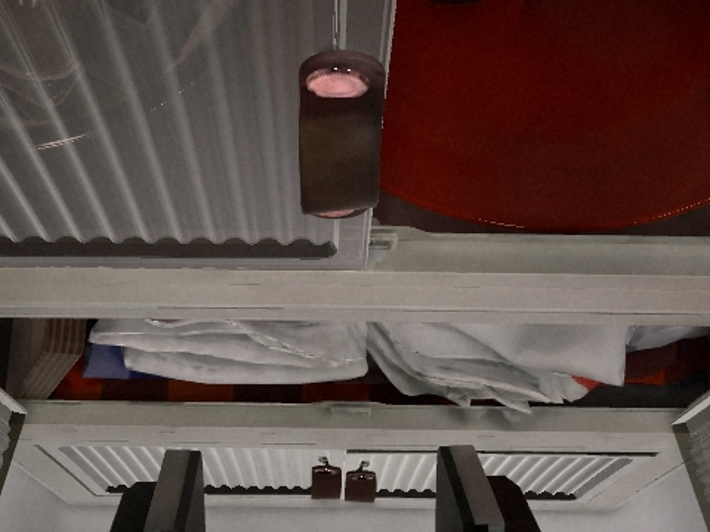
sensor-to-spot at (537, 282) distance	40.8 cm
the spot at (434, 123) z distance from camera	44.7 cm
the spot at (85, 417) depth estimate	64.5 cm
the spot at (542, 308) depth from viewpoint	43.6 cm
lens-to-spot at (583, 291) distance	41.7 cm
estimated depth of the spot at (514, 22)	46.5 cm
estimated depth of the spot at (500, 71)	45.7 cm
